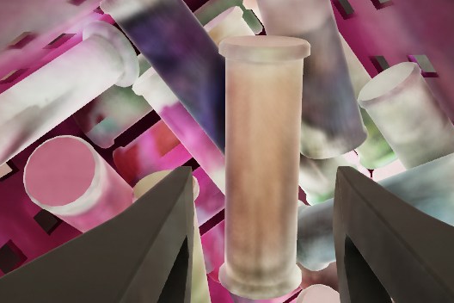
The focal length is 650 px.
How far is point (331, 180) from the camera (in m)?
0.163
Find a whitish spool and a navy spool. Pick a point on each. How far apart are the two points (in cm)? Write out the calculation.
Whitish spool: at (405, 94), depth ≈ 14.4 cm
Navy spool: at (165, 47), depth ≈ 13.7 cm
Gap in the image plane ≈ 5.3 cm
Depth gap = 14.4 − 13.7 = 0.7 cm
Total distance = √(gap in the image plane² + depth gap²) = √(5.3² + 0.7²) = 5.3 cm
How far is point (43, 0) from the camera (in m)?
0.123
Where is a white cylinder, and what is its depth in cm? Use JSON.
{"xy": [23, 114], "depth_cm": 14.0}
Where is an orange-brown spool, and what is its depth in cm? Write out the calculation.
Location: (255, 117)
Edges: (263, 299), (264, 35)
Apparent size = √((264 − 263)² + (299 − 35)²) = 264 px
True size ≈ 5.4 cm
Depth = focal length × true size / apparent size = 650 × 5.4 / 264 = 13.3 cm
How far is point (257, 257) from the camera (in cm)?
13.4
